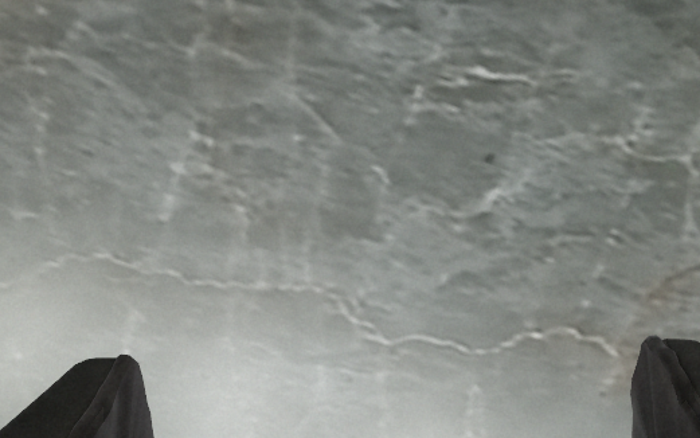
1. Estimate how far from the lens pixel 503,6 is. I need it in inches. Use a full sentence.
Pixel 503,6 has a depth from the camera of 5.8 inches.
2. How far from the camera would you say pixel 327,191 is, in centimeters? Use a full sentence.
Pixel 327,191 appears at a camera distance of 15.8 centimeters.
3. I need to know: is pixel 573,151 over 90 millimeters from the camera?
yes
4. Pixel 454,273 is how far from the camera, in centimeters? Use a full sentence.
From the lens, pixel 454,273 is about 16.3 centimeters away.
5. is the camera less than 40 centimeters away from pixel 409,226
yes
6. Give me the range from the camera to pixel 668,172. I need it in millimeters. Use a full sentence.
From the lens, pixel 668,172 is about 156 millimeters away.
